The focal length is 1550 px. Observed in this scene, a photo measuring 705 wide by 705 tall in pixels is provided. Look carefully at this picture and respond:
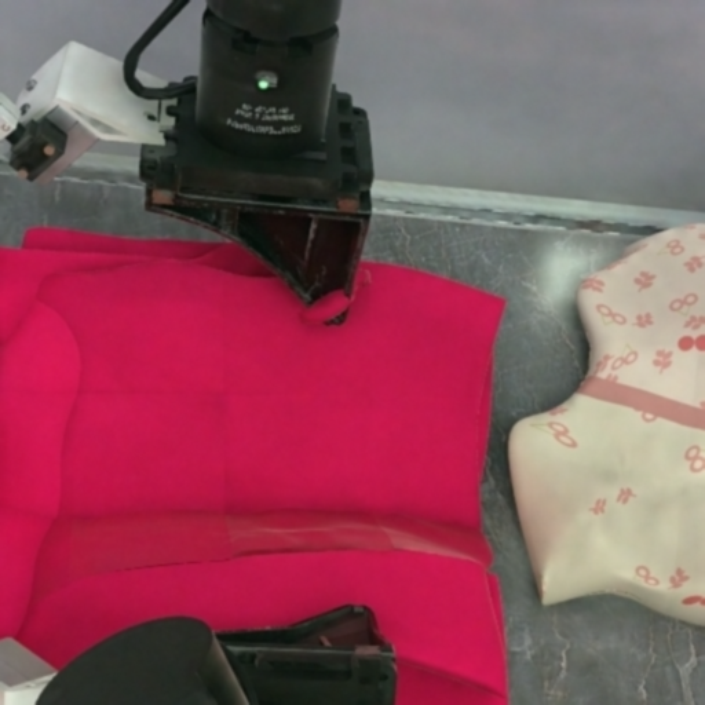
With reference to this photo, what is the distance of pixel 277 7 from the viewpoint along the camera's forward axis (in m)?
0.607

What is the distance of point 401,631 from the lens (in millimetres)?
633

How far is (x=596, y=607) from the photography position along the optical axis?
72.8cm

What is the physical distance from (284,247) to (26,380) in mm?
138

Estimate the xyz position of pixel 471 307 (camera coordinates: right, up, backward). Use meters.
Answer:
(0.058, 0.022, -0.748)

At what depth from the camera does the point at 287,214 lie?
66.4 centimetres

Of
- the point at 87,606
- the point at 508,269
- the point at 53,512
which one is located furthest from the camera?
the point at 508,269

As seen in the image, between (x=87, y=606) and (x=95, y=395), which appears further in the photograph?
(x=95, y=395)

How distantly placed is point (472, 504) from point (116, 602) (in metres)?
0.191

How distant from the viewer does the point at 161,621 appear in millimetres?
465

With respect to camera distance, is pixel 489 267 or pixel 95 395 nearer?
pixel 95 395

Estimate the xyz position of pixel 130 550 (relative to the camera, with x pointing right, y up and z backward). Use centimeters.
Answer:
(-9.6, -8.5, -66.7)

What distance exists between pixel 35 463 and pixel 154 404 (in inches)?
2.43

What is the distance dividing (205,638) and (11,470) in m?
0.286

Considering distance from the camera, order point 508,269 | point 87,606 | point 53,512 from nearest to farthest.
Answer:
point 87,606 < point 53,512 < point 508,269

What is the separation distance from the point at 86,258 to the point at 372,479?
0.171 meters

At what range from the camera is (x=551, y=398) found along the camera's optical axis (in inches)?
31.21

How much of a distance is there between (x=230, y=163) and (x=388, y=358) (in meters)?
0.137

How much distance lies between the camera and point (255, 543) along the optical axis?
2.177 ft

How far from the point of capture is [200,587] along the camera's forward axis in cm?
64.4

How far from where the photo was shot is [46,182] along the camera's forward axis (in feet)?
2.221

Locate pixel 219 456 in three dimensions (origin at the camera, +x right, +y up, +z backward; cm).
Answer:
(-6.2, -4.9, -72.7)
